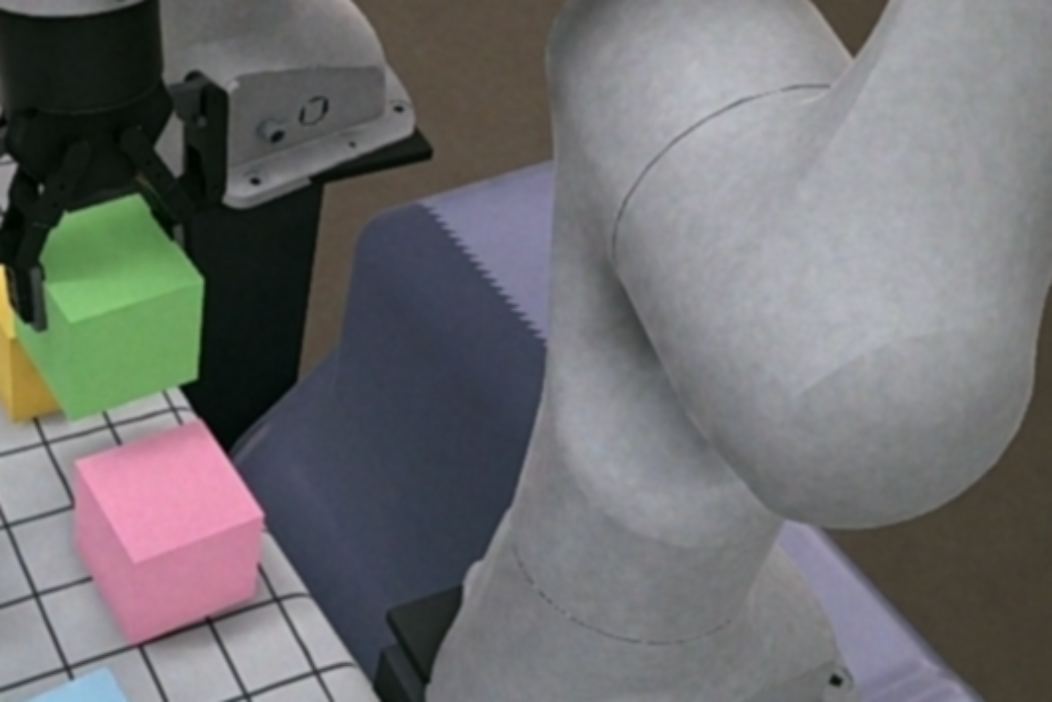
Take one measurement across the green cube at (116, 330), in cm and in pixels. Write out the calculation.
Real size ~ 9.7 cm
Edges: (75, 211), (140, 397)
Size in the image = sqrt((140 - 75)**2 + (397 - 211)**2) = 197 px
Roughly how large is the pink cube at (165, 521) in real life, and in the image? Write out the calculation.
Real size ~ 9.7 cm
Edges: (133, 441), (204, 616)
Size in the image = sqrt((204 - 133)**2 + (616 - 441)**2) = 189 px
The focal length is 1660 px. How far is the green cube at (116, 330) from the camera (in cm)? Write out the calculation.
Distance from the camera = focal length * real size / size in the image = 1660 * 9.7 / 197 = 81.7 cm
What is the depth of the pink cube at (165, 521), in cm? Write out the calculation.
Distance from the camera = focal length * real size / size in the image = 1660 * 9.7 / 189 = 85.2 cm
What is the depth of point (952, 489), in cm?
52.2
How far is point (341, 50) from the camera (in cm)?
108.0
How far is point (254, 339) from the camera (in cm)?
121.4
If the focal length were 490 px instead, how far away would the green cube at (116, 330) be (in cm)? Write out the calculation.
Distance from the camera = focal length * real size / size in the image = 490 * 9.7 / 197 = 24.1 cm
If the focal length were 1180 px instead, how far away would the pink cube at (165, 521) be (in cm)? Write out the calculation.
Distance from the camera = focal length * real size / size in the image = 1180 * 9.7 / 189 = 60.6 cm
